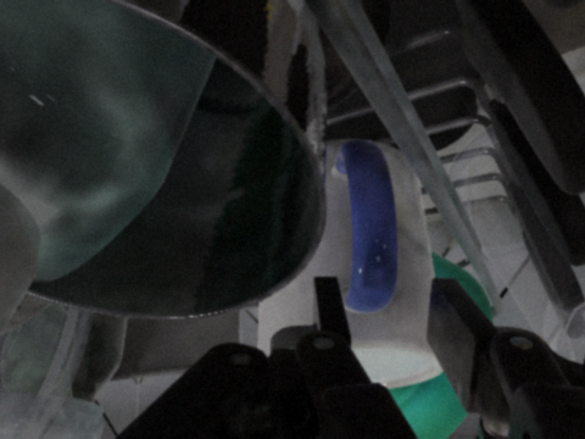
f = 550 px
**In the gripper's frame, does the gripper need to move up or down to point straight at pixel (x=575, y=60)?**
Up

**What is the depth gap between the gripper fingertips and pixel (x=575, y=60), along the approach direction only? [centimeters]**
About 17.3 cm

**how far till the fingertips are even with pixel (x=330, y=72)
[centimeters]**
About 3.6 cm

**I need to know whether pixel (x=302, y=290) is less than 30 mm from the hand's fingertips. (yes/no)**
No

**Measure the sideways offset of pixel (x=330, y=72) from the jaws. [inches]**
0.5 in left

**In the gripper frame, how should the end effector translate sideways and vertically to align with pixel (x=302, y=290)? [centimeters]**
2.1 cm left / 1.7 cm down

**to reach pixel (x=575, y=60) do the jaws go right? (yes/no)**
Yes

